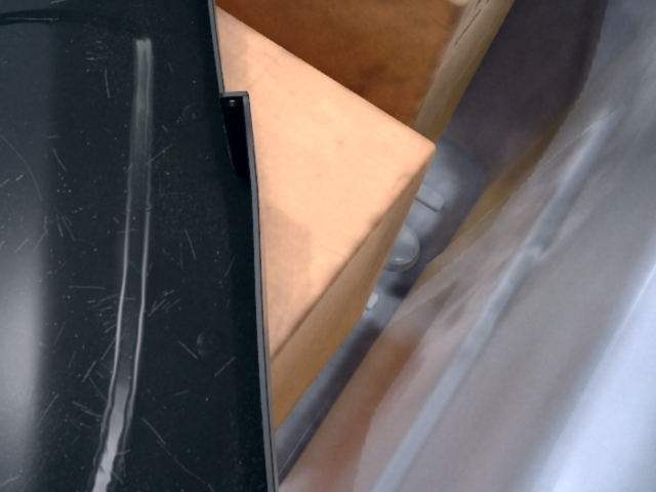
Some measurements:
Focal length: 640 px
(1) What's the z-distance of point (601, 33) from the camera? (in cm)
Solution: 36.3 cm.
(2) Find the distance between point (626, 131) and the camera. (in cm)
Solution: 22.4 cm.
(3) Point (388, 304) or point (542, 219): which one is nearer the camera?
Solution: Point (542, 219).
(4) What depth would a depth sensor at the camera report for point (163, 382)? (in cm)
Solution: 18.9 cm.
(5) If I'm looking through this camera, how far away is point (239, 353)? (in cm)
Solution: 18.7 cm.
(6) Say whether point (315, 424) is located less than 70 cm from the camera that shot this.
Solution: Yes.
